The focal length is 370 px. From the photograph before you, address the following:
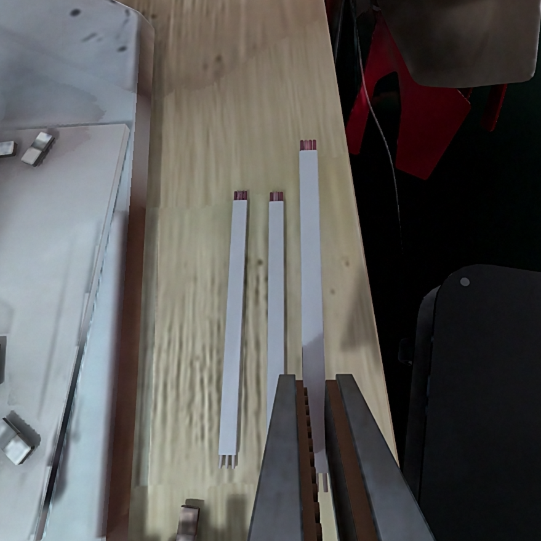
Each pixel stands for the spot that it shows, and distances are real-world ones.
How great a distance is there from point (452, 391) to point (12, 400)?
1.553ft

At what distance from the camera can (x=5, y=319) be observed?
0.140 meters

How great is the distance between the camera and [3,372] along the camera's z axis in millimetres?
133

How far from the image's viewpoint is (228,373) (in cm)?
14.0

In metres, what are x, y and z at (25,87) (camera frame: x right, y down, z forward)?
(-0.117, -0.088, 0.180)

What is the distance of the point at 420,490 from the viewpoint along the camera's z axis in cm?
43.5

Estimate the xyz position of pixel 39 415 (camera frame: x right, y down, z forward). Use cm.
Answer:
(-7.8, 4.9, 12.7)

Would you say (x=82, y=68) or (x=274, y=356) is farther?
(x=82, y=68)

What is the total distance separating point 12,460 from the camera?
0.120 metres

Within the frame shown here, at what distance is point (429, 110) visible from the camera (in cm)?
72.4

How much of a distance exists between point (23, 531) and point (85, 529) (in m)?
0.018

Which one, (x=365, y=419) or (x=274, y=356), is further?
(x=274, y=356)

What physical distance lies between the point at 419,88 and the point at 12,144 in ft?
2.322

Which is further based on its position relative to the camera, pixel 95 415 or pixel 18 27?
pixel 18 27

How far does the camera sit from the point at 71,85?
0.580 feet

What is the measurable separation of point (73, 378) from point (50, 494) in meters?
0.036

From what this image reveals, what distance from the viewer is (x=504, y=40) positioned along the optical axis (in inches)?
15.70

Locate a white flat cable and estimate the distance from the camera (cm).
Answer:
(310, 234), 11.9 cm
